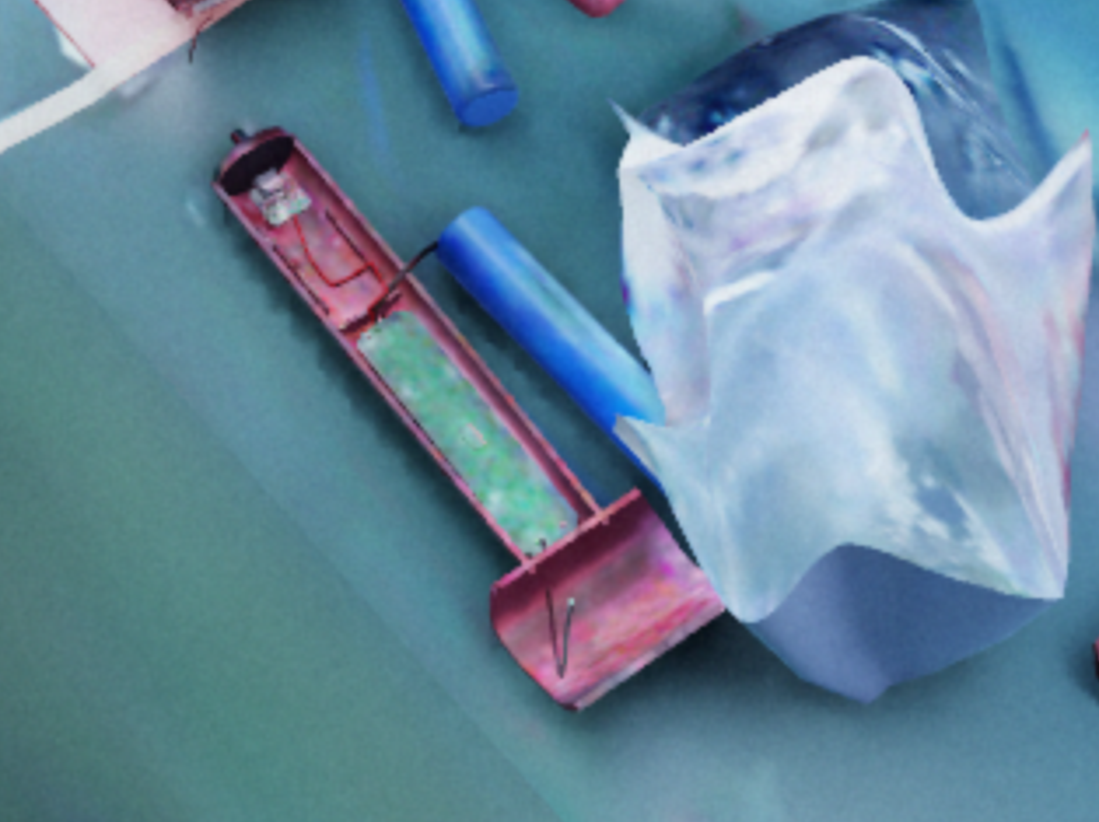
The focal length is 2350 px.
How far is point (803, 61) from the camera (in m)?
0.84
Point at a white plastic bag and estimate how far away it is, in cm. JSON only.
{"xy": [855, 473], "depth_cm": 66.6}
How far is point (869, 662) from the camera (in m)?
0.74
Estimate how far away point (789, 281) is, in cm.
70.4
